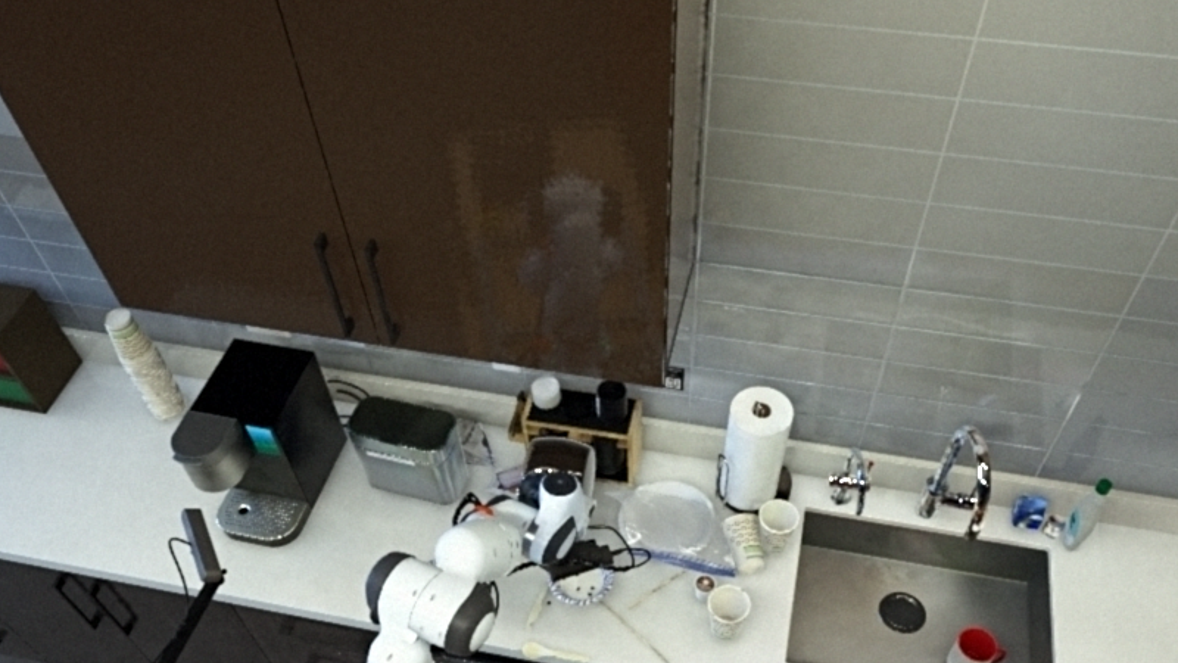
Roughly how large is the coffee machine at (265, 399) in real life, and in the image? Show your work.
Real span ≈ 36.0 cm
Opposite edges: (250, 490), (274, 345)
Span in pixels = √((274 - 250)² + (490 - 345)²) = 147 px
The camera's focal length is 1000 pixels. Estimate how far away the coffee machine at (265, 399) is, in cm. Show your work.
Distance from the camera = focal length · real span / span in pixels = 1000 · 36.0 / 147 = 244.9 cm
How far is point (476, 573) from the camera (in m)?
1.62
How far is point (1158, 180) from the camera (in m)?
1.65
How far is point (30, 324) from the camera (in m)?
2.52
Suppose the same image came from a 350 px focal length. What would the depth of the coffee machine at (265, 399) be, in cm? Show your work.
Distance from the camera = focal length · real span / span in pixels = 350 · 36.0 / 147 = 85.7 cm
